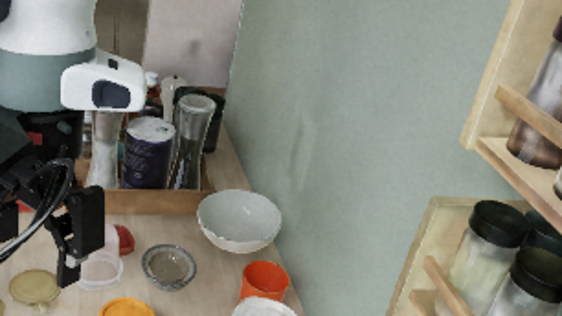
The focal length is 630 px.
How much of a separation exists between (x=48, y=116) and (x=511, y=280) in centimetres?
35.9

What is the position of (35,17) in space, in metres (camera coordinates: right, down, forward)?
(-0.182, -0.104, 0.446)

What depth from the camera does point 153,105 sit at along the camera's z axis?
1251 millimetres

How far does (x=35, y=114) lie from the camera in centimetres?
48.4

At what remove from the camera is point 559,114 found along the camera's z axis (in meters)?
0.422

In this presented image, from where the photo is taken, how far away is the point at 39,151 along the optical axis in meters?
0.497

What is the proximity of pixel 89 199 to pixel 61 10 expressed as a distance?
155 mm

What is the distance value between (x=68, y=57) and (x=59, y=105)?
0.039m

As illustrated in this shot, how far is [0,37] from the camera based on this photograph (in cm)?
45.1

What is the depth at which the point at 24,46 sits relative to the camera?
45.1 centimetres

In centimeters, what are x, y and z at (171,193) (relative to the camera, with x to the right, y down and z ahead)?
(-19.5, 6.2, 110.0)

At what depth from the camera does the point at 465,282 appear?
49.7cm

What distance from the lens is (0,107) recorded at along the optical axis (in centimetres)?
47.0
